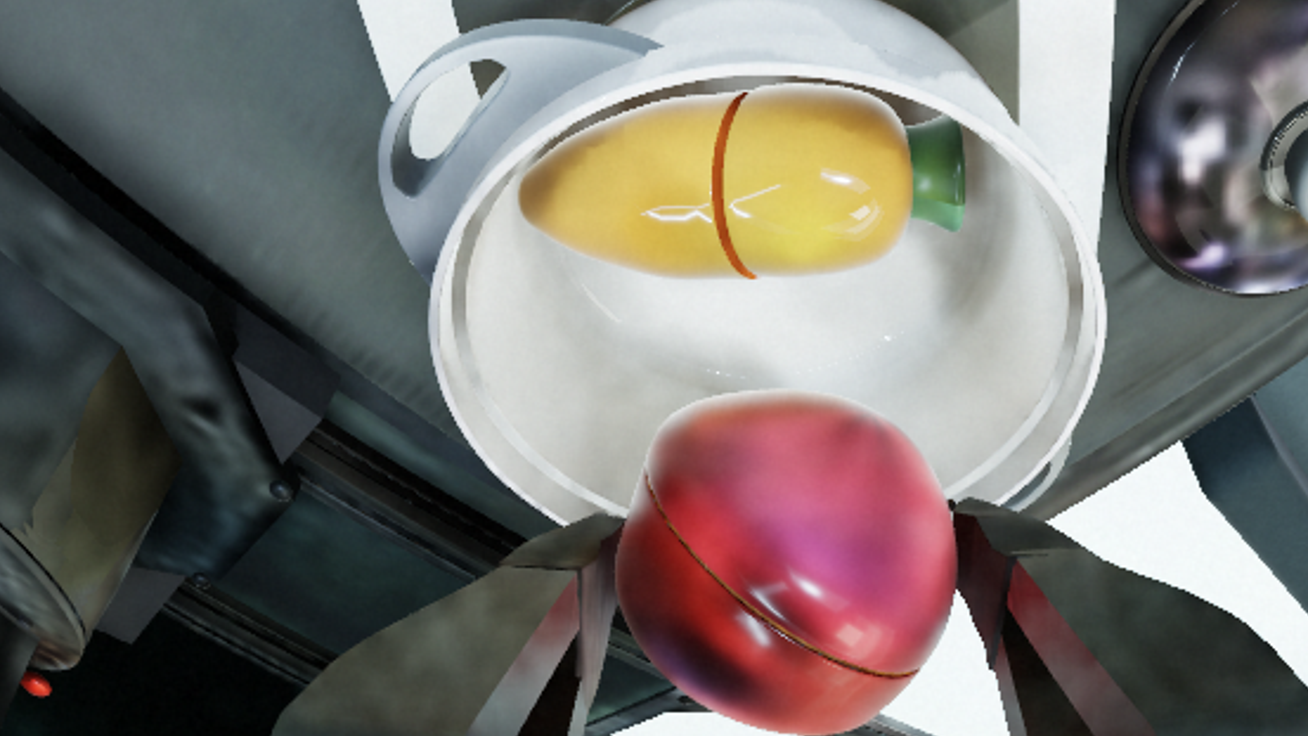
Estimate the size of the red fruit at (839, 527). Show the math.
Real size ≈ 5.0 cm
Endpoints: (671, 415), (953, 603)
Size in the image = √((953 - 671)² + (603 - 415)²) = 339 px
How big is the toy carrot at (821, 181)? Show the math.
Real size ≈ 4.3 cm
Endpoints: (723, 181), (964, 181)
Size in the image = 964 - 723 = 241 px
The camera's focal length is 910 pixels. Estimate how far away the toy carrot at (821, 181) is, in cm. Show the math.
Depth = focal length · real size / size in the image = 910 · 4.3 / 241 = 16.2 cm
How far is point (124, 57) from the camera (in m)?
0.206
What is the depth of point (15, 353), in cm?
19.5
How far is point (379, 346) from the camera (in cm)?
27.2
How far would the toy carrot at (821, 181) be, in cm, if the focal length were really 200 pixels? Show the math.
Depth = focal length · real size / size in the image = 200 · 4.3 / 241 = 3.6 cm
